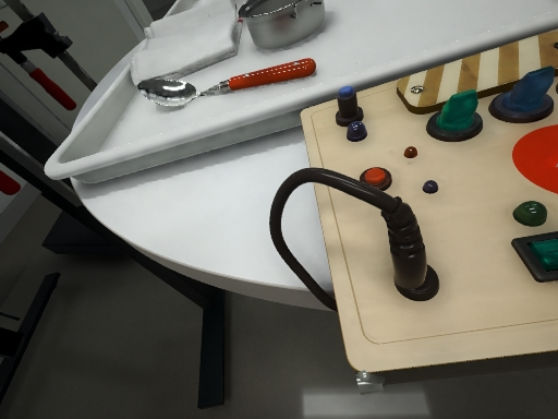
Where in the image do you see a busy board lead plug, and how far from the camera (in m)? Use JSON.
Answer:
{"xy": [407, 256], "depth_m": 0.076}

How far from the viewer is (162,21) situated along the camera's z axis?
1.373 ft

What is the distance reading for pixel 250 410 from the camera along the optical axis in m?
0.750

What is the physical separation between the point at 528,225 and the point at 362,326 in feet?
0.212

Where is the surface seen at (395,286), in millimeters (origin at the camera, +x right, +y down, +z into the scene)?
(39, 26, 93)

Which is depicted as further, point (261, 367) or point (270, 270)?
point (261, 367)

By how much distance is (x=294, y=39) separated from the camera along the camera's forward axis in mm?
298

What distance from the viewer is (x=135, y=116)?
32.4 cm

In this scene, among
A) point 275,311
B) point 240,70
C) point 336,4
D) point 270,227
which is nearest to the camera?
point 270,227

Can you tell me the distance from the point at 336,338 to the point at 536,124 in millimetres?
794

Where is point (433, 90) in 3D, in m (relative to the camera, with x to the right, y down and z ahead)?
(0.080, -0.062, 0.143)

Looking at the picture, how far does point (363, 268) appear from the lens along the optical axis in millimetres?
100

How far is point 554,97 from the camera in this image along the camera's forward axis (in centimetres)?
12.1

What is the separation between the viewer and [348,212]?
0.117 metres

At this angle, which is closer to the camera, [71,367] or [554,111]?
[554,111]

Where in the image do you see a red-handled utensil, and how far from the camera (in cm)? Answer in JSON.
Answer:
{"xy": [174, 98], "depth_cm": 30.6}

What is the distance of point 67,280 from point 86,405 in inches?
24.68

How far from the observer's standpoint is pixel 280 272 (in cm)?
14.2

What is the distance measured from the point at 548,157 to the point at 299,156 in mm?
127
